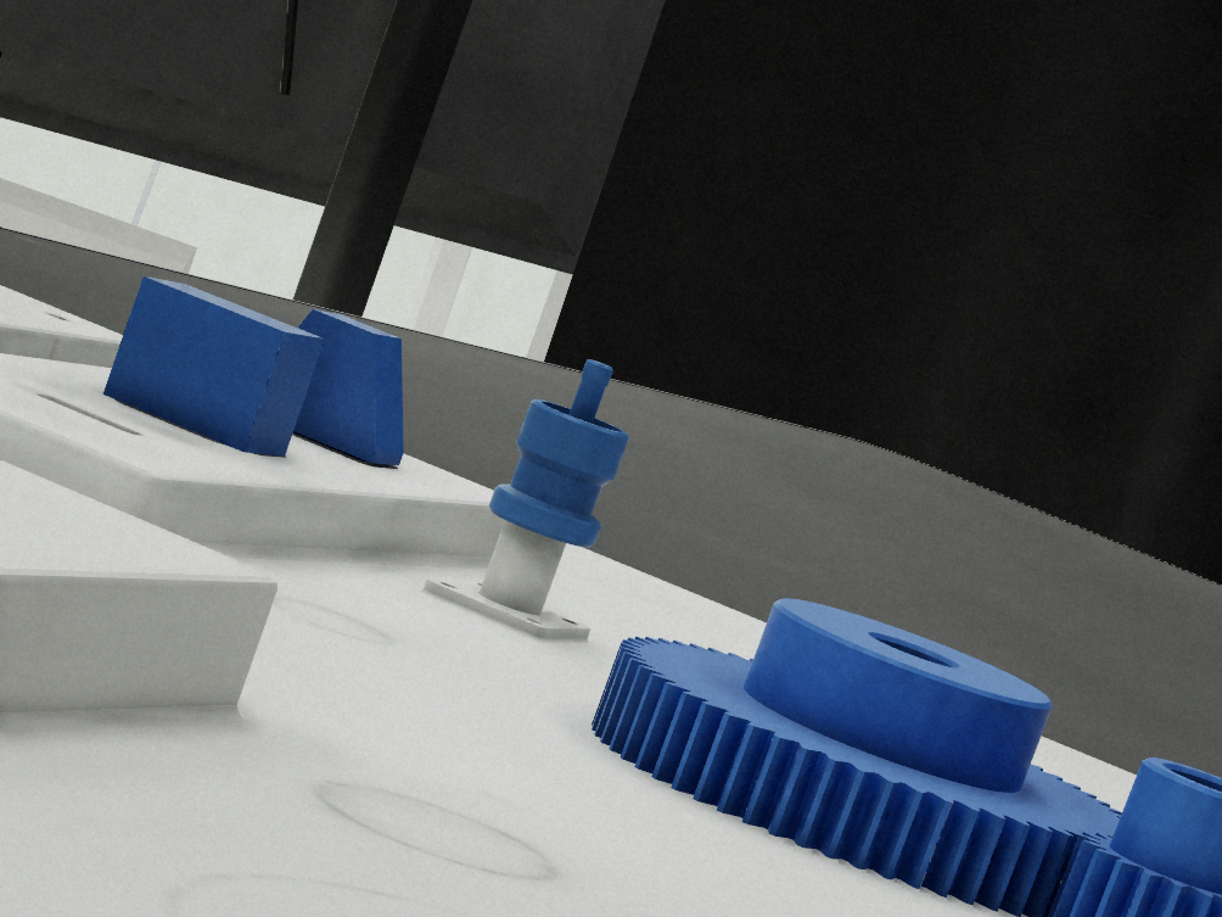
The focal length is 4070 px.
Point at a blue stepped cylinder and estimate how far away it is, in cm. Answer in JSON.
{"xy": [561, 497], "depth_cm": 50.9}
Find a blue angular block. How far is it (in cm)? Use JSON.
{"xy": [205, 346], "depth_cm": 51.1}
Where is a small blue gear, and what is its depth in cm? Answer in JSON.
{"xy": [1183, 909], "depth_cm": 42.9}
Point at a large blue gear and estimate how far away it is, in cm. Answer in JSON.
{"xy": [941, 764], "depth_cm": 44.3}
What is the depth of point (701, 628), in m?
0.578
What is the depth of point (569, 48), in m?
2.491
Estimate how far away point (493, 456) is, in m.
0.777
